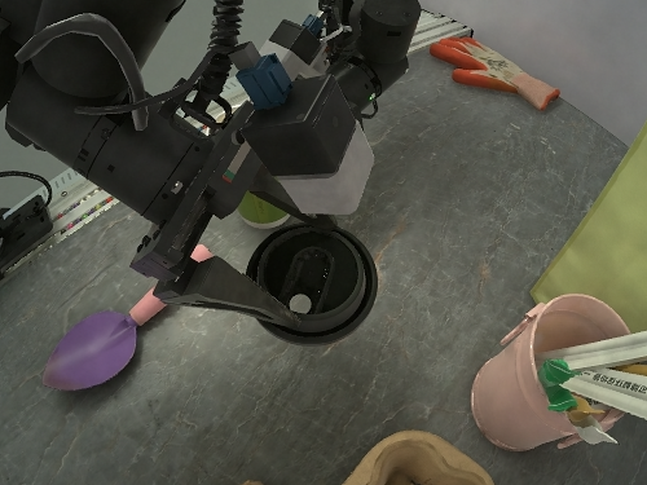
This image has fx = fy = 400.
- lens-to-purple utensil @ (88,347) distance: 12.9 in
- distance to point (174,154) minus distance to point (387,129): -13.0 in
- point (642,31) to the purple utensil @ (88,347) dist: 34.4 in
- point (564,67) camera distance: 23.9 in
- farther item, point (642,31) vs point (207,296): Point (642,31)
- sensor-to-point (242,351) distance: 13.4 in
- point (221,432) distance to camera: 11.7 in
